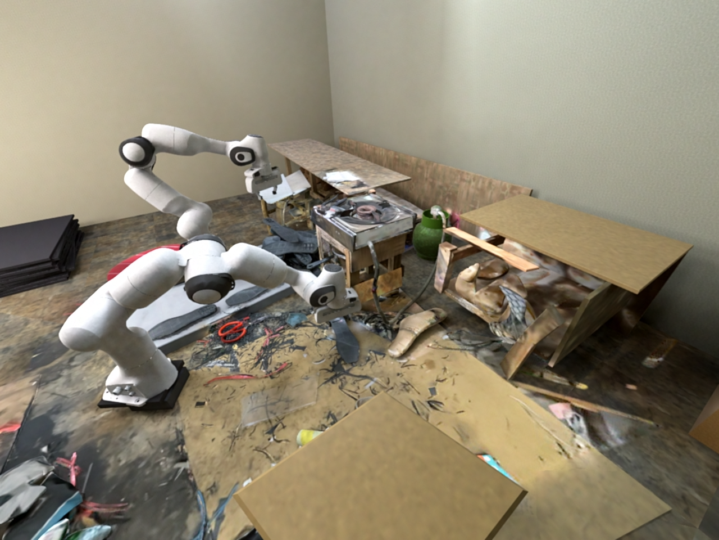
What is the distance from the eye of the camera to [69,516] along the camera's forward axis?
76.6cm

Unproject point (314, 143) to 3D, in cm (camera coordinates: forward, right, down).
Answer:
(252.1, -39.2, -110.8)

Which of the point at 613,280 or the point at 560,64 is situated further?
the point at 560,64

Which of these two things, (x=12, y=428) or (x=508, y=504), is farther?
(x=12, y=428)

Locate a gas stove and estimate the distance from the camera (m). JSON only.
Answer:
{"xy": [378, 217], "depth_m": 1.144}

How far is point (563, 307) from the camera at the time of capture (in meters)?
1.183

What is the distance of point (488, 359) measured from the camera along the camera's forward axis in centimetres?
115.0

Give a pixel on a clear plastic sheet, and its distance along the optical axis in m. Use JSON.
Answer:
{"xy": [277, 398], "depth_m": 1.025}

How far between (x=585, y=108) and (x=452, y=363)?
3.987ft

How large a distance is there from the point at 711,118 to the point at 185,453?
79.31 inches

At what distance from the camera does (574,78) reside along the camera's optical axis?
4.011 feet

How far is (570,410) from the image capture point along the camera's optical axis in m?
0.968

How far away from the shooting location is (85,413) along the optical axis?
3.296 feet

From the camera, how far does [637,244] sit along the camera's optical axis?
99.7 cm

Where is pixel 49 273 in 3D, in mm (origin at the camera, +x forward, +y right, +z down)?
(1627, -1759, 18)

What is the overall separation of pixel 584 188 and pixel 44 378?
2.413 m

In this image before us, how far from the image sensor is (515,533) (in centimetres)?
71.3

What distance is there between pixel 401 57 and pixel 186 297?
204.0 centimetres
